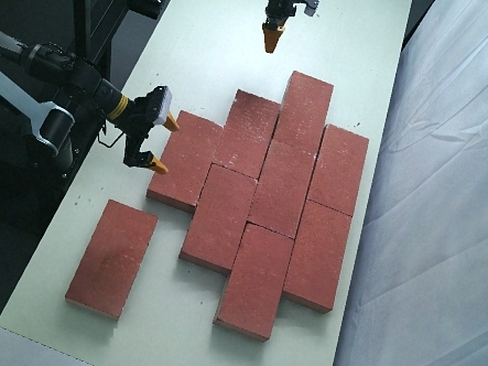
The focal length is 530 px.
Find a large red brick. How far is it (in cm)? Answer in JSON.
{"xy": [182, 148], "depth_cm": 127.4}
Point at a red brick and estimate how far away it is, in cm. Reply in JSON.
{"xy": [258, 300], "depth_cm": 113.9}
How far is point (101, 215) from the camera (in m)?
1.164
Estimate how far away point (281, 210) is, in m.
1.244
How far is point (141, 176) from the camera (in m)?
1.277
